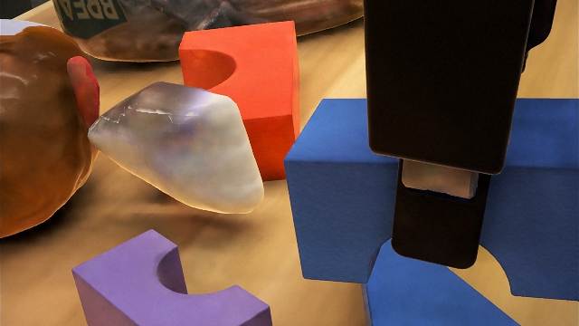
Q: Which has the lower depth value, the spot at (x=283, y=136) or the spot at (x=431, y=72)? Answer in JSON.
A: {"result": "spot at (x=431, y=72)"}
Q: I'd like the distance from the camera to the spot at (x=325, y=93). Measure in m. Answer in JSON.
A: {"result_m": 0.522}
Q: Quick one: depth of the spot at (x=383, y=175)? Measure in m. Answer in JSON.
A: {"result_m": 0.202}
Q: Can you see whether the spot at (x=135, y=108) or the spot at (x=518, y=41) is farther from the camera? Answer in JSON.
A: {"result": "spot at (x=135, y=108)"}
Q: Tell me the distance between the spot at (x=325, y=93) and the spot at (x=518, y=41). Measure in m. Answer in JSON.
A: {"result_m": 0.392}
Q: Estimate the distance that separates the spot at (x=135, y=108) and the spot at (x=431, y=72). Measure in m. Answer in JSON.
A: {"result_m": 0.232}
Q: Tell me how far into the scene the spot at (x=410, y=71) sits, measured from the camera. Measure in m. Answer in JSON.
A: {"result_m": 0.143}
